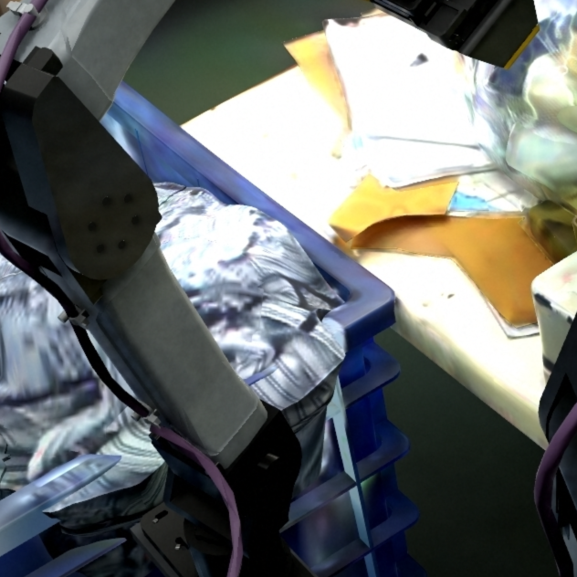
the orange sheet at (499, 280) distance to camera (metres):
1.3
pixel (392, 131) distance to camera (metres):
1.4
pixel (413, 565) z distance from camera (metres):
1.5
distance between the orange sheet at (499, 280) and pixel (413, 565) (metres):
0.4
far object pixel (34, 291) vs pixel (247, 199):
pixel (247, 199)
